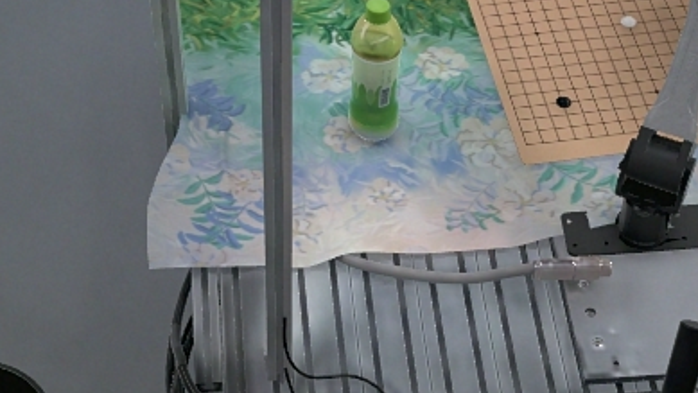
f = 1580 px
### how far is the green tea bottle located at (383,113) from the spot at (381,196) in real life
0.11 m

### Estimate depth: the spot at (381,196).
2.04 m

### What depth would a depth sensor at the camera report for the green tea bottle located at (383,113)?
2.06 m

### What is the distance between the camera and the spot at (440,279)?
1.92 m

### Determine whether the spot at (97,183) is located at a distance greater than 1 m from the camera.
Yes

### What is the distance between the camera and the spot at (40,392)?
2.38 m

